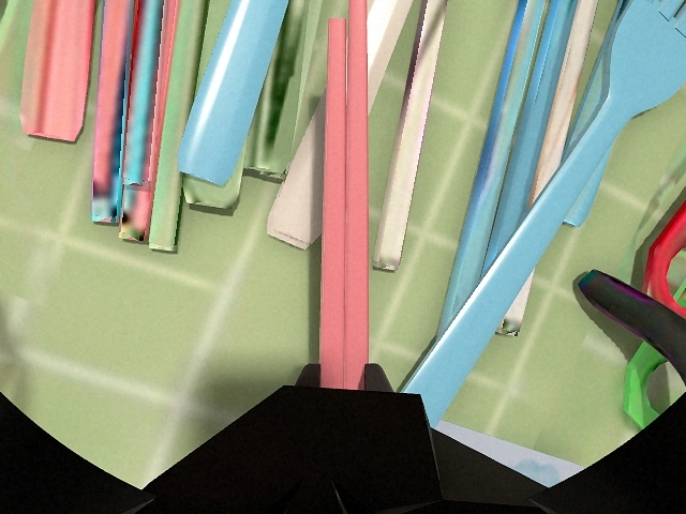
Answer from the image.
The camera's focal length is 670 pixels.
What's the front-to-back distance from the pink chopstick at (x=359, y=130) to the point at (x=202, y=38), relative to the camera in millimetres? 26 mm
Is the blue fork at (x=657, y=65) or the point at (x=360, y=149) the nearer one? The point at (x=360, y=149)
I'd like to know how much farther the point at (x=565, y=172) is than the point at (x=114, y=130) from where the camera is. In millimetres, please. 25 mm
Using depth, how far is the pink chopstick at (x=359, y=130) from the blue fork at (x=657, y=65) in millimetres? 99 mm
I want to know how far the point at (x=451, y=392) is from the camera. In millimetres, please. 172 mm
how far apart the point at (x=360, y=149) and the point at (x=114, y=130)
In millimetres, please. 58 mm
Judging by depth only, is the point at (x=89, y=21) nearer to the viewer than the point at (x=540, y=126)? Yes
